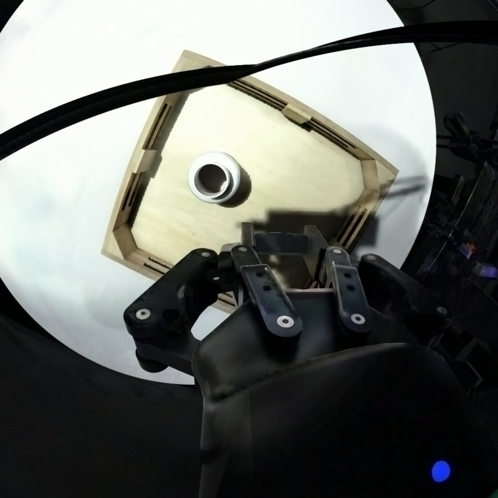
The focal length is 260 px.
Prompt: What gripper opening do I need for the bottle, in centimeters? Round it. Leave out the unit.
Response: 5

